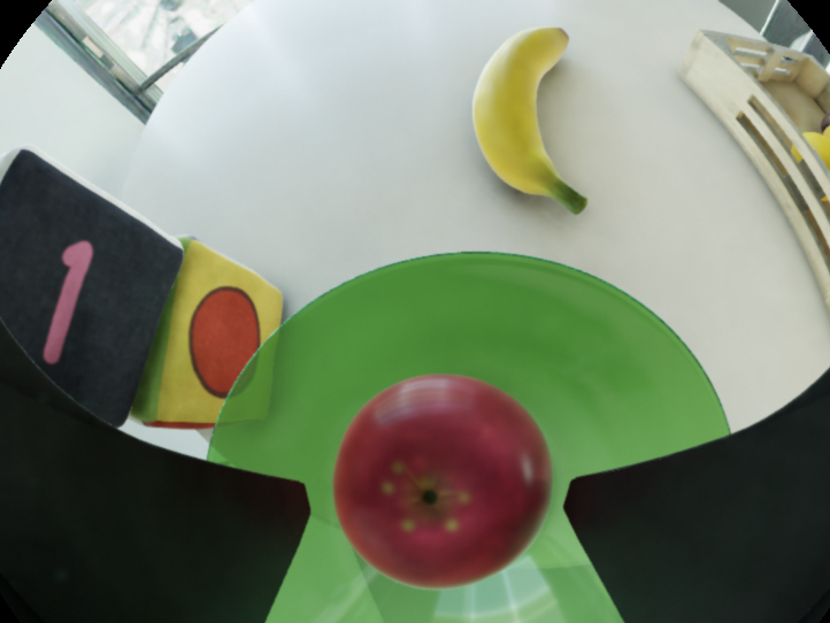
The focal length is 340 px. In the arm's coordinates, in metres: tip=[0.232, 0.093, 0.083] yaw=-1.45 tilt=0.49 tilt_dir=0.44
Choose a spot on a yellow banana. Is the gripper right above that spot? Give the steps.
Yellow banana: pixel (519, 128)
Going straight down, the gripper lands at: (454, 463)
Offset right in the picture ≈ 0.039 m
Offset up in the picture ≈ 0.156 m
Picture right, in the arm's axes = (cos(yaw), sin(yaw)) = (cos(-1.45), sin(-1.45)) = (0.121, -0.993)
Picture up, in the arm's axes = (-sin(yaw), cos(yaw)) = (0.993, 0.121)
Move = offset right × picture right + offset up × picture up = 0.039 × (0.121, -0.993) + 0.156 × (0.993, 0.121) = (0.160, -0.020) m
New position = tip + move = (0.232, 0.093) + (0.160, -0.020) = (0.392, 0.073) m
Distance to move = √(0.160² + (-0.020)²) = 0.161 m
Lined up (within 0.02 m)? 0.161 ≥ 0.02, so no
